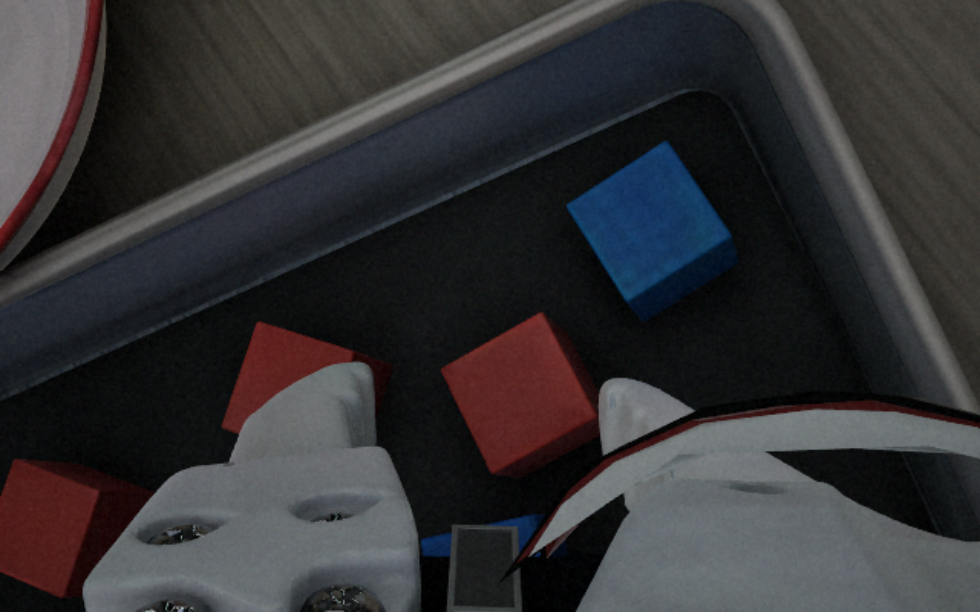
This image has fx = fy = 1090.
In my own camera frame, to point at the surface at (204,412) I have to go down.
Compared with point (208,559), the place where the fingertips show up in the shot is higher.
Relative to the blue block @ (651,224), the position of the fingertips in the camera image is lower.
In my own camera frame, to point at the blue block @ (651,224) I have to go up.
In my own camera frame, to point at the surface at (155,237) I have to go up.
